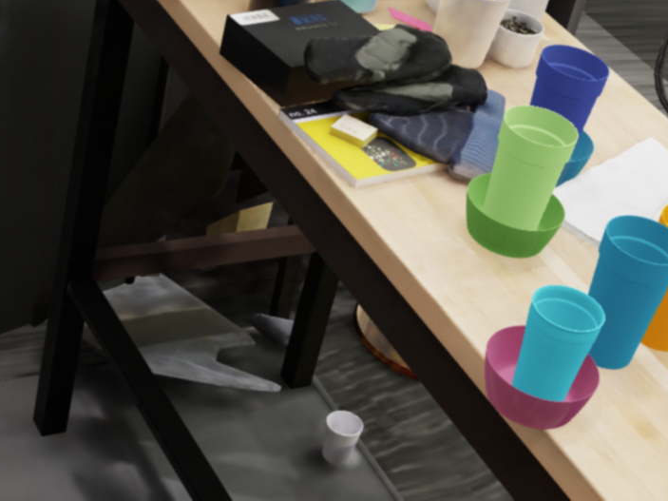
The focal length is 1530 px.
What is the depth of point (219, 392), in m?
3.043
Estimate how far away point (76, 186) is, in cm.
253.6
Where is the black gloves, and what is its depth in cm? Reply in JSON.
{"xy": [396, 82], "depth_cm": 196.3}
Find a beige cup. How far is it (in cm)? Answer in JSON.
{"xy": [460, 5], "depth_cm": 209.9}
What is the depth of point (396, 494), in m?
2.919
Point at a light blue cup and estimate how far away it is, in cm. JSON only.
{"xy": [556, 344], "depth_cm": 148.8}
